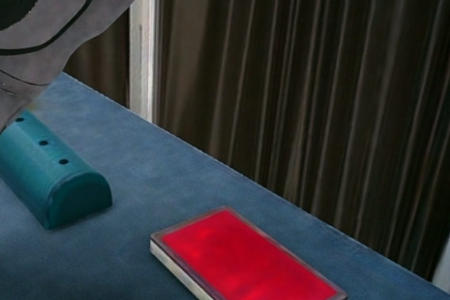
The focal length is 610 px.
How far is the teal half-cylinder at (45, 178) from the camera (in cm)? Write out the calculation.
Actual span ~ 6.2 cm
Edges: (21, 202), (75, 151)
Span in pixels = sqrt((75 - 21)**2 + (202 - 151)**2) = 74 px
Depth = focal length * actual span / span in pixels = 610 * 6.2 / 74 = 51.1 cm
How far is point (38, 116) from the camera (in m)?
0.642
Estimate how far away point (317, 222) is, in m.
0.488
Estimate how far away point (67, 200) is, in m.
0.473
